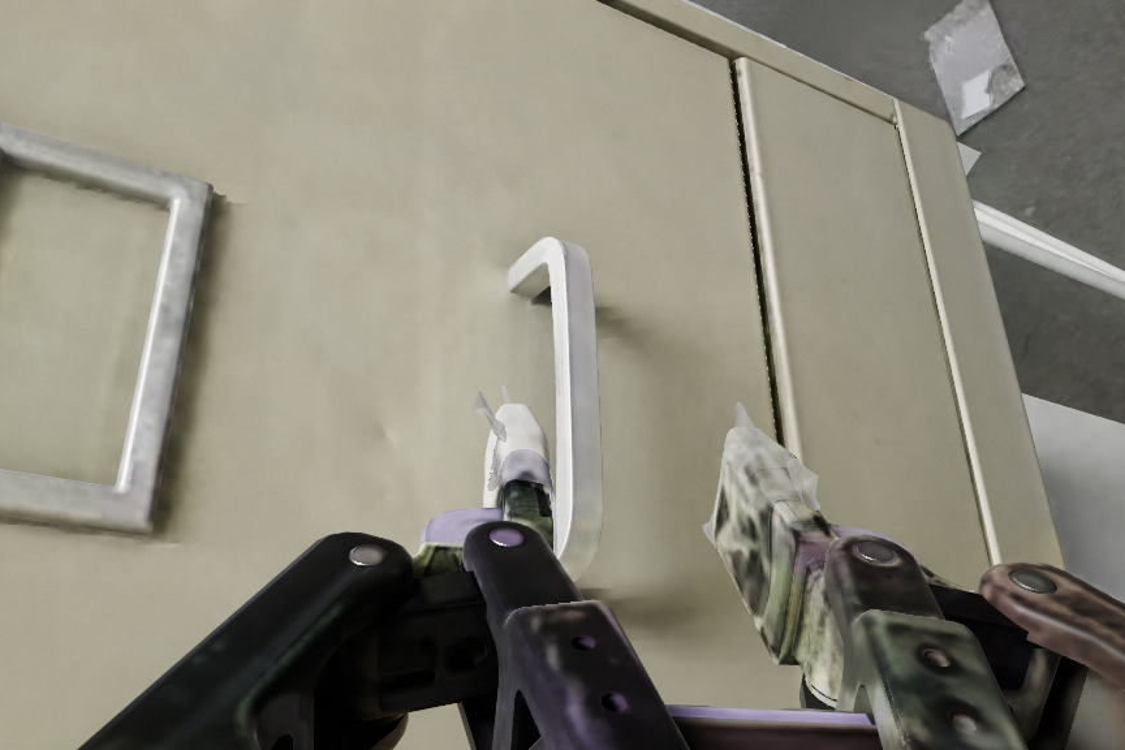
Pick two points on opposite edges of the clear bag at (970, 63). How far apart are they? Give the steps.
Real span ≈ 13.2 cm
Opposite edges: (936, 77), (1009, 48)
Span in pixels = √((1009 - 936)² + (77 - 48)²) = 79 px
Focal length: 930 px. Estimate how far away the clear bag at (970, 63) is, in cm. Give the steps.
Distance from the camera = focal length × real span / span in pixels = 930 × 13.2 / 79 = 155.4 cm
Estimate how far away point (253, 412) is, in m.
0.217
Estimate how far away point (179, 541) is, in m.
0.198
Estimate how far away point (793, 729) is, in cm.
9.5
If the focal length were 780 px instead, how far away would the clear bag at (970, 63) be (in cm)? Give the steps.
Distance from the camera = focal length × real span / span in pixels = 780 × 13.2 / 79 = 130.3 cm
